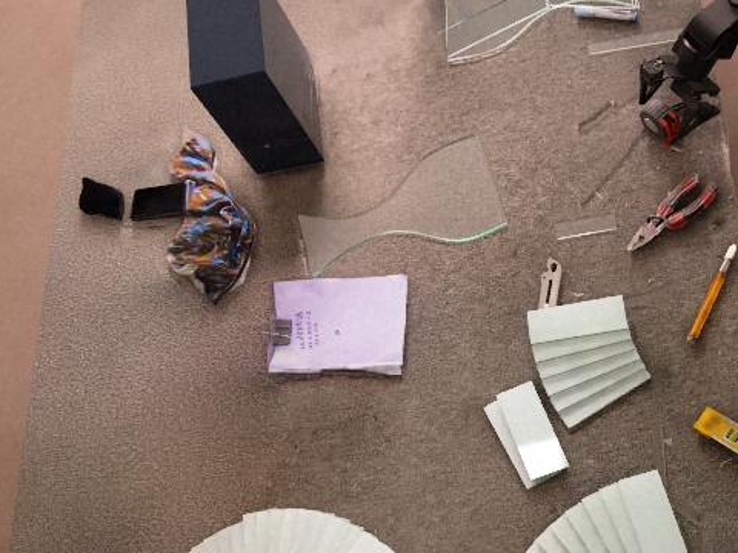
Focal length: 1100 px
Query: depth from camera for the black box at 279,108
Options: 3.4 feet | 6.5 feet | 1.7 feet
Result: 6.5 feet
Query: What's the depth of the curved clear glass plate at 440,203 in this frame?
Options: 26.1 feet | 3.3 feet | 13.1 feet | 6.6 feet
Result: 6.6 feet
Query: how about the point at 517,172, is it farther than 3 feet from the camera
Options: Yes | No
Result: Yes
Query: What's the depth of the orange glass cutter at 732,248 in this frame?
Options: 5.9 feet | 12.8 feet
Result: 5.9 feet
Query: Compute the norm of the vector from the point at 105,453 to the curved clear glass plate at 440,203.
Options: 2.5 feet | 4.7 feet
Result: 2.5 feet
